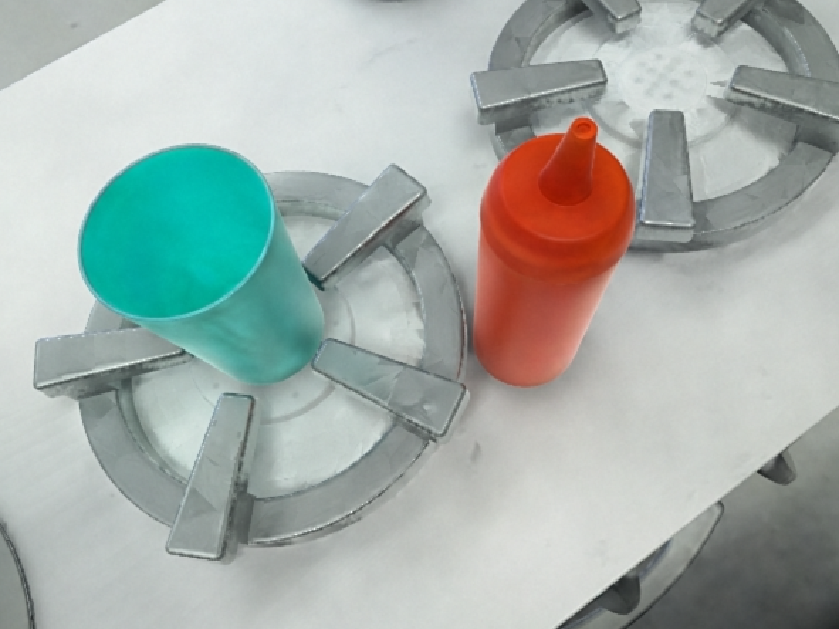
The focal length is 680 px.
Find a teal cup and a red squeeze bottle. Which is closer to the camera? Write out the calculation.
Teal cup: at (207, 269), depth ≈ 21.3 cm
Red squeeze bottle: at (544, 317), depth ≈ 16.7 cm
Depths: 16.7 < 21.3
Answer: red squeeze bottle
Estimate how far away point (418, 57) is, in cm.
28.1
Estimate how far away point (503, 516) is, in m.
0.210
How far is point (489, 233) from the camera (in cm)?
15.0
